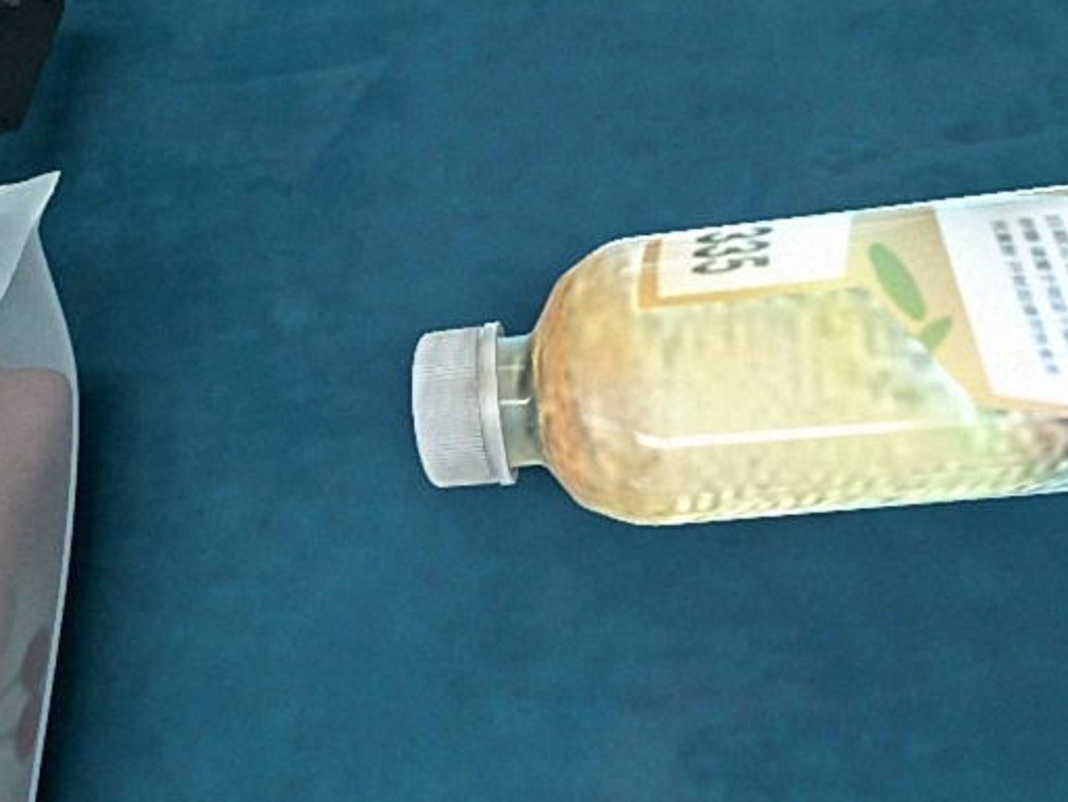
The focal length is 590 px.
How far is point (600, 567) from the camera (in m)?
0.15
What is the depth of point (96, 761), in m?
0.15
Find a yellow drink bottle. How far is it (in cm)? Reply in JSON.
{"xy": [781, 386], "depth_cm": 10.1}
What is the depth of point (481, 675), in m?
0.14
